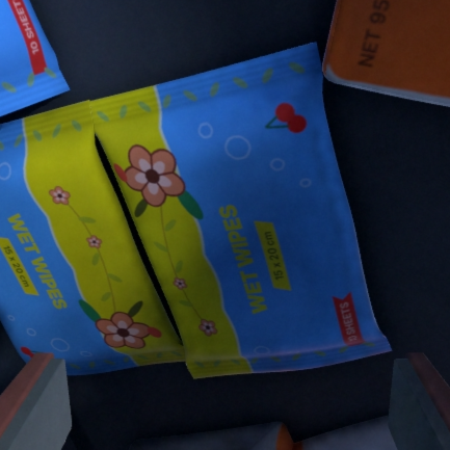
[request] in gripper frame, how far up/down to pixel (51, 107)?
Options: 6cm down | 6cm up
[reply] 6cm up
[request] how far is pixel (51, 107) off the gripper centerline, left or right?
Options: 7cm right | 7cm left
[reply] 7cm left
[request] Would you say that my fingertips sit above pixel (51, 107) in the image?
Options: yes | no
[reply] no
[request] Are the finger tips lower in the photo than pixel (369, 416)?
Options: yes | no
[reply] no
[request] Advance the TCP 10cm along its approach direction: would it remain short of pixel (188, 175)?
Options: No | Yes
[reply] No
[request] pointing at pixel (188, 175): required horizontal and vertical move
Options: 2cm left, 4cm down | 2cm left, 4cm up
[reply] 2cm left, 4cm up
